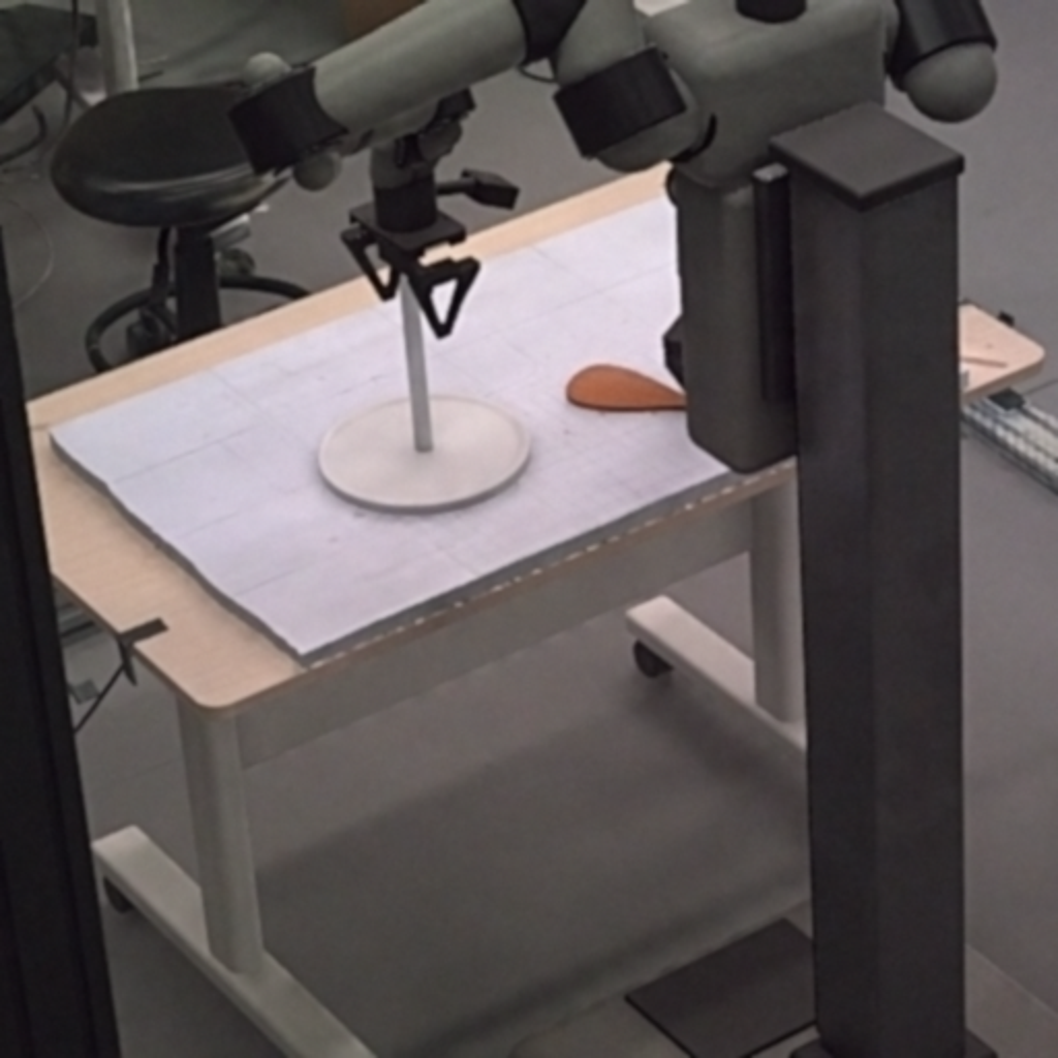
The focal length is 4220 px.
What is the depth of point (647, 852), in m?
4.66
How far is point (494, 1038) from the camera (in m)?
4.41
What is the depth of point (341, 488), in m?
4.08
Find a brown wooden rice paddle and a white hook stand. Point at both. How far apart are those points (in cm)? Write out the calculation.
Brown wooden rice paddle: at (596, 381), depth ≈ 423.4 cm
White hook stand: at (441, 457), depth ≈ 412.4 cm
Difference across the image ≈ 17.2 cm
Depth difference = 423.4 − 412.4 = 11.0 cm
Distance = √(difference across the image² + depth difference²) = √(17.2² + 11.0²) = 20.4 cm
